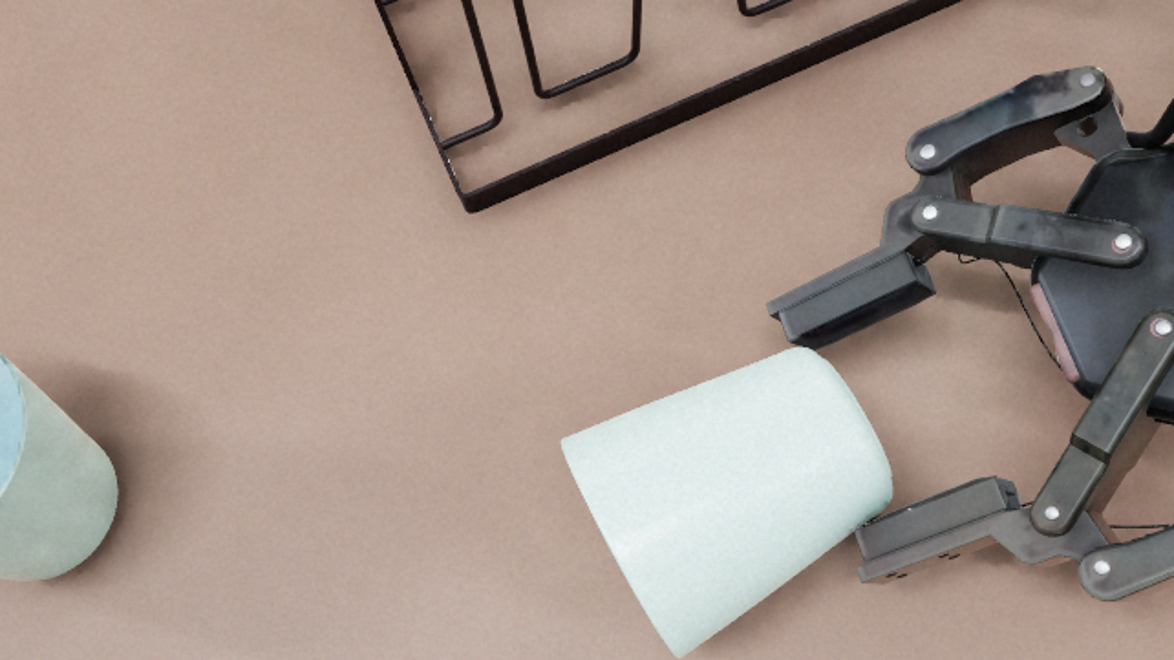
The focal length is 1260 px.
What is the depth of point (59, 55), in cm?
55.0
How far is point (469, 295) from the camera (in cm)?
48.3
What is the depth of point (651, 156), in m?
0.497
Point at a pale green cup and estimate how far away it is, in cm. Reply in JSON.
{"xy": [803, 454], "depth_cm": 36.5}
